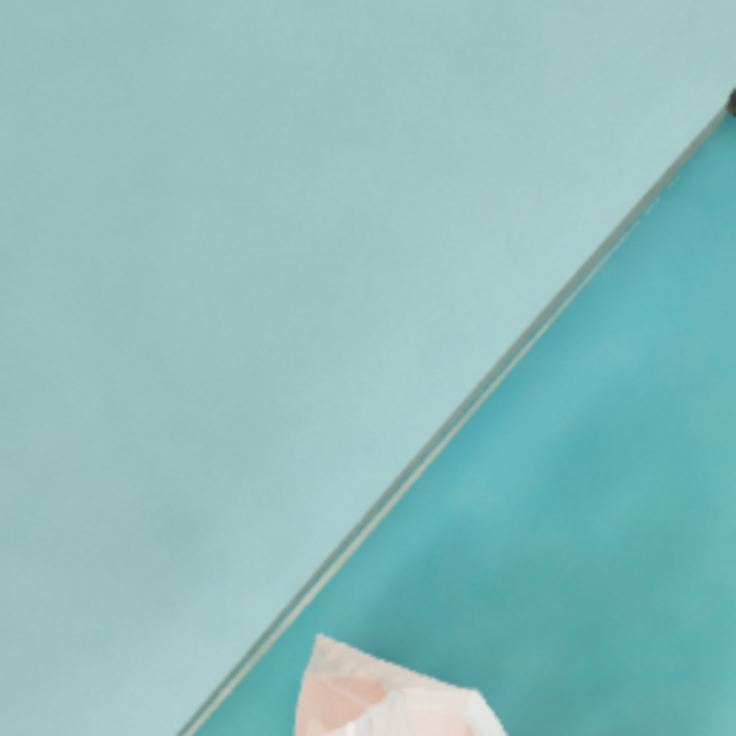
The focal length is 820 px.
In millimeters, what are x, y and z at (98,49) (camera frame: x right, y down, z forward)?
(-48, -57, 134)

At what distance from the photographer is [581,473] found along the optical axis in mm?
250

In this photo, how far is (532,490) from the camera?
257 mm

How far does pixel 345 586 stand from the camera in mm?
282

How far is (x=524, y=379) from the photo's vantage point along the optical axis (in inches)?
10.51

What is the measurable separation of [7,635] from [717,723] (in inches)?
8.50

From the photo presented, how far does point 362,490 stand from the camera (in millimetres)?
272

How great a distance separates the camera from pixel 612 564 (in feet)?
0.782

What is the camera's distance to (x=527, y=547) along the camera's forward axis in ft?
0.830

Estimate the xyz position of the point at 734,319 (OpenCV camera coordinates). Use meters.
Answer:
(0.113, -0.018, 0.237)

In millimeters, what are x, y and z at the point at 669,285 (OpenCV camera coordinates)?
(95, -28, 250)

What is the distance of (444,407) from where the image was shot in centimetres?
26.7

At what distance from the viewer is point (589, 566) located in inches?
9.51
